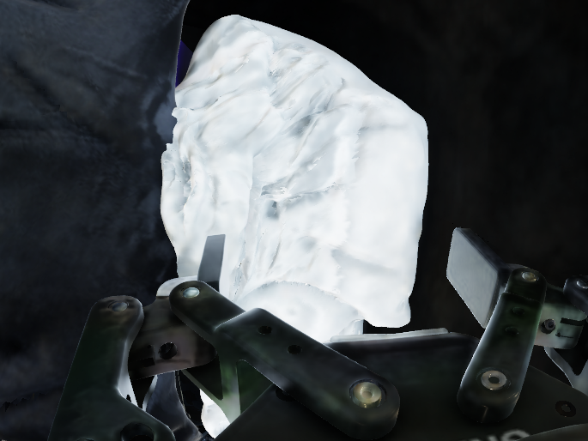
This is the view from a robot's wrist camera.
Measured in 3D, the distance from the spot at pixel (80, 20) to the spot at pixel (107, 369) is 13 cm.
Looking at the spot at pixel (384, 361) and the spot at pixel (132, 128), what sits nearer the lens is the spot at pixel (384, 361).
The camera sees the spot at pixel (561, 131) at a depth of 14 cm.
